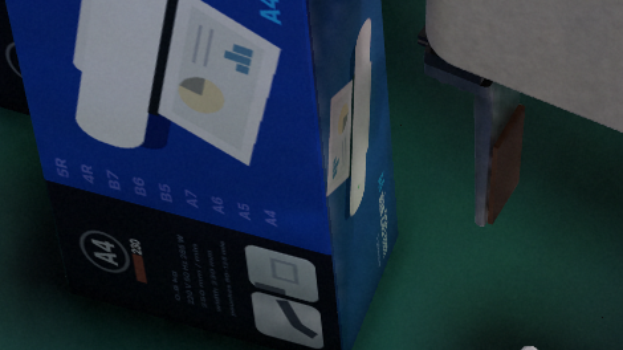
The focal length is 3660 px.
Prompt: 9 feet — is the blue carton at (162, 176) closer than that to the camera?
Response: Yes.

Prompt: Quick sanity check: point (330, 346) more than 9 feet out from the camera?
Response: No.

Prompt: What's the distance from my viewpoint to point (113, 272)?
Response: 5.1 feet.

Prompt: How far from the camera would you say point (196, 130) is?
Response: 4.7 feet.

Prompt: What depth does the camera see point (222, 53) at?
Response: 4.5 feet.

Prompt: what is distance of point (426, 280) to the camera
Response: 5.1 feet.

